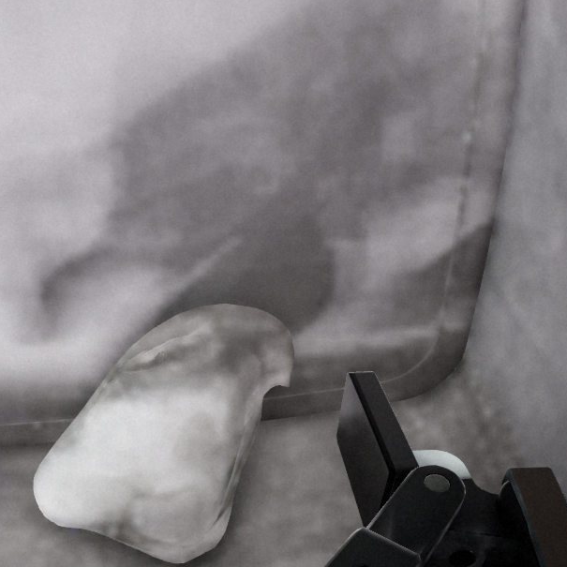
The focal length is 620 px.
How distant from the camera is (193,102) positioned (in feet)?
0.42

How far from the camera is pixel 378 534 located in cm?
9.2

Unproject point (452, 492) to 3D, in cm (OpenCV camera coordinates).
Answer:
(3.2, 3.8, 10.7)

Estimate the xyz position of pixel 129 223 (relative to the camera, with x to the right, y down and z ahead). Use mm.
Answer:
(-36, -14, 142)

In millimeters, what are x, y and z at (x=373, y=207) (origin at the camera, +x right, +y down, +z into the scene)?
(23, -19, 152)

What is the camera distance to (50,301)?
15.1 centimetres

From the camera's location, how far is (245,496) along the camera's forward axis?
0.576ft

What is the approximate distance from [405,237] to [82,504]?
0.11 m

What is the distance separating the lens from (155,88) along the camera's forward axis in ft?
0.41

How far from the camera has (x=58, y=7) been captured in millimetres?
108

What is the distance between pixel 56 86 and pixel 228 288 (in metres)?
0.07

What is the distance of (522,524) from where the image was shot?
100 millimetres

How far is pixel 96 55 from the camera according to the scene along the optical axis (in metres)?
0.12

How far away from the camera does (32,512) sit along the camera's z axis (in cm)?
16.7
